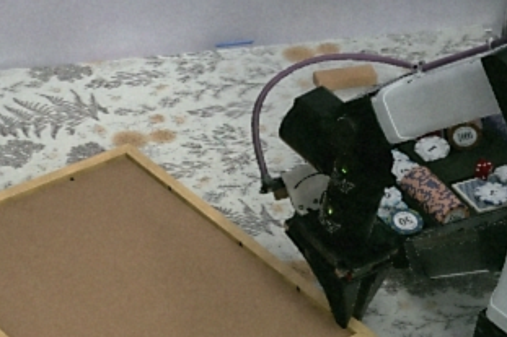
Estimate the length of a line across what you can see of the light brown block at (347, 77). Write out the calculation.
Physical size ≈ 8.0 cm
Edge pixels: (313, 81), (376, 74)
Size in pixels = √((376 − 313)² + (81 − 74)²) = 63 px
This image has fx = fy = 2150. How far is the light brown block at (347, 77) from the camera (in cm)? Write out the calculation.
Depth = focal length × physical size ÷ size in pixels = 2150 × 8.0 ÷ 63 = 273.0 cm
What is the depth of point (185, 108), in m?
2.624
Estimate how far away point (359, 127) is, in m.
2.081
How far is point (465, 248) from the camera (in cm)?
219.7
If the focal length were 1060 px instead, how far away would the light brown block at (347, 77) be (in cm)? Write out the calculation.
Depth = focal length × physical size ÷ size in pixels = 1060 × 8.0 ÷ 63 = 134.6 cm
